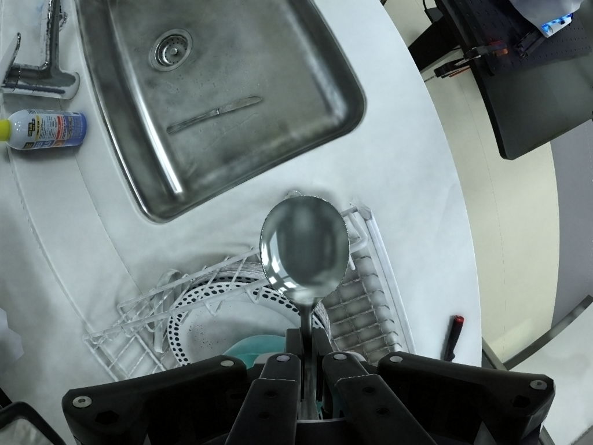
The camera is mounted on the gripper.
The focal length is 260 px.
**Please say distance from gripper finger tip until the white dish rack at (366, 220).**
156 mm

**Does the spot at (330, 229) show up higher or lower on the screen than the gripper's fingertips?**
higher

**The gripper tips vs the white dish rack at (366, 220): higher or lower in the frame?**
lower

